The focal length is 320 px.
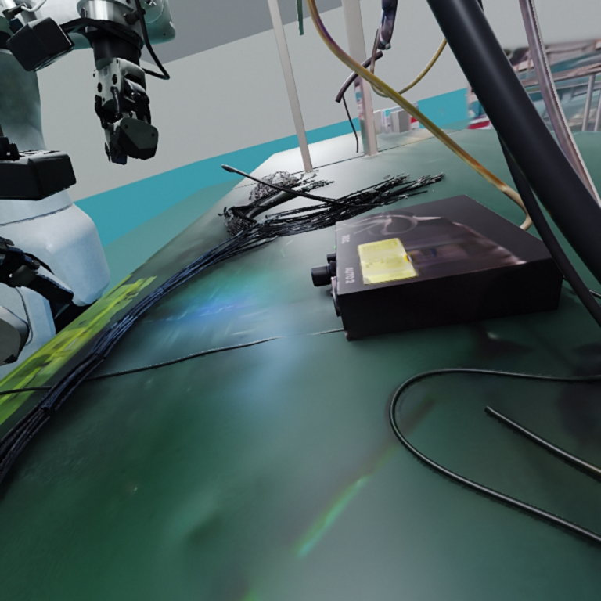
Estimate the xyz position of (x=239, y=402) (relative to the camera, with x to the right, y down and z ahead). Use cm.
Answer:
(-5.6, 9.3, 29.2)

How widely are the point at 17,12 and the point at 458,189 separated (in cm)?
76.0

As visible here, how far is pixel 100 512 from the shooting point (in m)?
0.230

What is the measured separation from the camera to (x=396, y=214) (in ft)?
1.532

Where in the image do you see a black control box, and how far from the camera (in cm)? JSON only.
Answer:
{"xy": [368, 271], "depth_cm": 32.8}

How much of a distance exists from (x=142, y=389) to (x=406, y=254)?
319mm

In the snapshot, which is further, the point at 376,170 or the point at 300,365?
the point at 376,170

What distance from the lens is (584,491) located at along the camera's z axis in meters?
0.168

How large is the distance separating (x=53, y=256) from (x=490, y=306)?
718 mm

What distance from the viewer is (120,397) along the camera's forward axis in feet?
1.122

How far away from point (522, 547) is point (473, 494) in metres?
0.029

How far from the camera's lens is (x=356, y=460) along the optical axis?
0.706 feet

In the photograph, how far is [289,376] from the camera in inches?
12.03

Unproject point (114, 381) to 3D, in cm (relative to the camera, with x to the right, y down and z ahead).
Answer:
(-21.6, 9.4, 37.2)

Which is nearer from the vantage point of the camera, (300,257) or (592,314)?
(592,314)

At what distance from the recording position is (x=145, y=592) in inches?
7.06

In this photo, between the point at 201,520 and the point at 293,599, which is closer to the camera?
the point at 293,599

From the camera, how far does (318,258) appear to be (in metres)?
0.557
